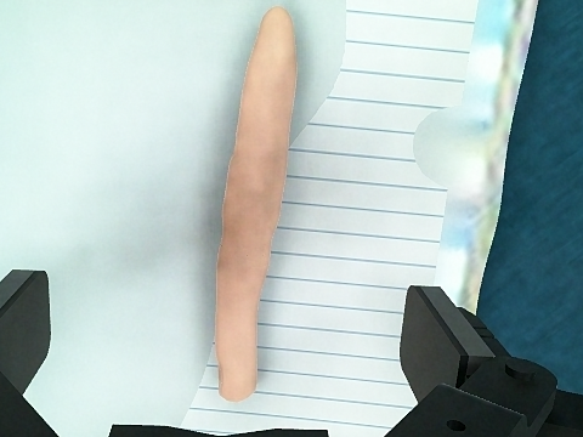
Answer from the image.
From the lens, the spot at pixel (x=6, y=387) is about 8.2 centimetres away.
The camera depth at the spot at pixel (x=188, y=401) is 19.1 centimetres.
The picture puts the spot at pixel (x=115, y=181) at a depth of 17.2 centimetres.
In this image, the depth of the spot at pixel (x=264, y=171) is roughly 15.8 centimetres.
